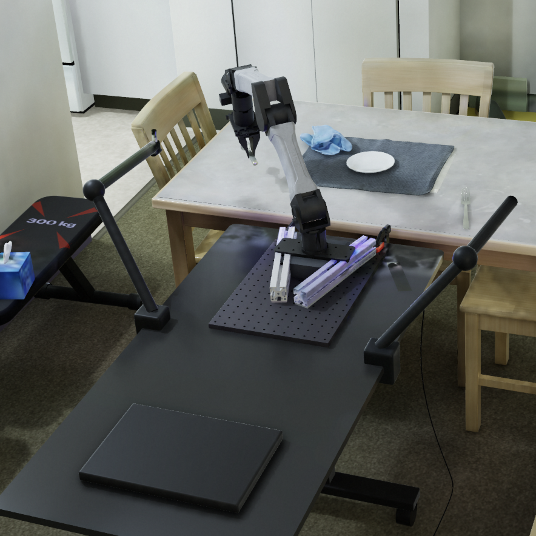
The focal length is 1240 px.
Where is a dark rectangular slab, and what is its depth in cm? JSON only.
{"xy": [159, 452], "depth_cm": 253.8}
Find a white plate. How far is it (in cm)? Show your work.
Position in the image: (371, 164)
Edges: (346, 161), (394, 161)
Size in pixels = 394 - 346 = 48 px
Real size ≈ 14.0 cm
Distance = focal length · real size / size in pixels = 1240 · 14.0 / 48 = 361.7 cm
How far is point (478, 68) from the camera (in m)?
3.93
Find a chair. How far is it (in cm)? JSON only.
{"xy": [517, 304], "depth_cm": 349.7}
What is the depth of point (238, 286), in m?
3.11
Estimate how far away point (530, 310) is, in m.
3.47
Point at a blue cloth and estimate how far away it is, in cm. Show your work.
Position in the image: (324, 139)
Edges: (319, 152), (334, 129)
Size in pixels = √((334 - 319)² + (152 - 129)²) = 27 px
Real size ≈ 8.3 cm
Distance = focal length · real size / size in pixels = 1240 · 8.3 / 27 = 381.2 cm
